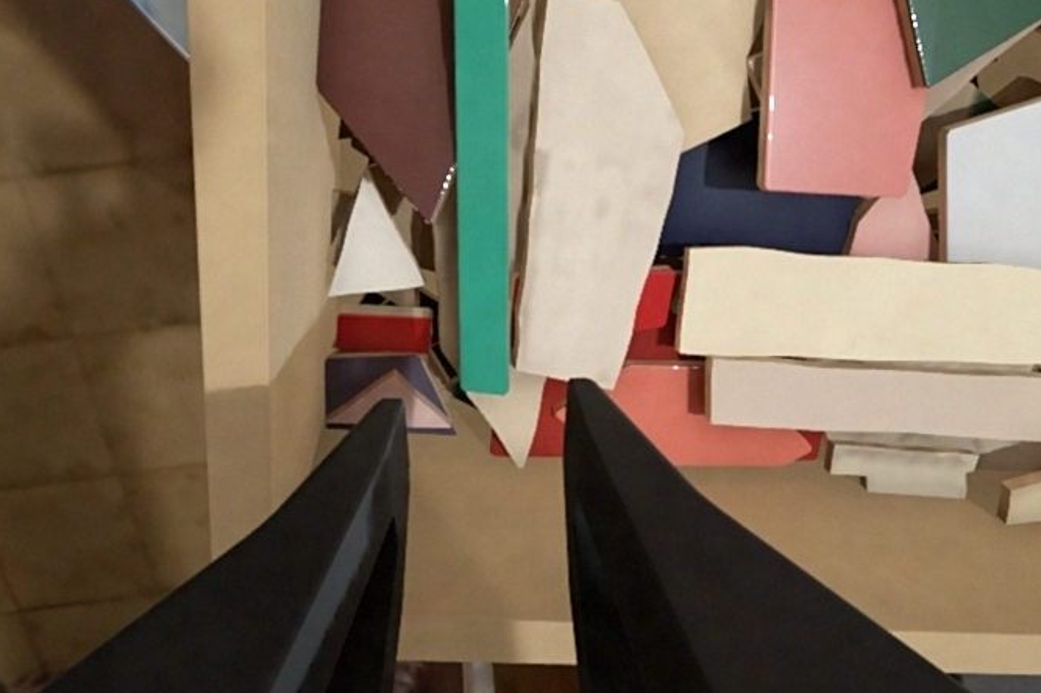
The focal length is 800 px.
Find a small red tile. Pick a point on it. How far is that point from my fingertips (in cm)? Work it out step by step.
Where the fingertips would meet: pixel (486, 425), depth ≈ 10.3 cm
Small red tile: pixel (386, 326), depth ≈ 16.7 cm
Forward = object depth - fingertip depth = 16.7 - 10.3 = 6.4 cm
Right of the fingertips ≈ -2.1 cm
Down from the fingertips ≈ -1.4 cm
Total distance = √(forward² + right² + down²) = √(6.4² + (-2.1)² + (-1.4)²) = 6.9 cm
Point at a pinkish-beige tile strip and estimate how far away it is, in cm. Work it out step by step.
Position in the image: (973, 409)
Opposite edges: (876, 432), (880, 363)
Apparent size = √((880 - 876)² + (432 - 363)²) = 69 px
Physical size ≈ 1.5 cm
Distance = focal length · physical size / apparent size = 800 · 1.5 / 69 = 17.4 cm
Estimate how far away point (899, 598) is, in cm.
14.4
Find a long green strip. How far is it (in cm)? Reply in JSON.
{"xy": [475, 170], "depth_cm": 13.5}
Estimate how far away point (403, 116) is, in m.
0.136
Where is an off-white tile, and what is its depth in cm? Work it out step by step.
Position in the image: (614, 209)
Opposite edges: (529, 183), (670, 194)
Apparent size = √((670 - 529)² + (194 - 183)²) = 141 px
Physical size ≈ 2.7 cm
Distance = focal length · physical size / apparent size = 800 · 2.7 / 141 = 15.3 cm
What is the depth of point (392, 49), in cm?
13.5
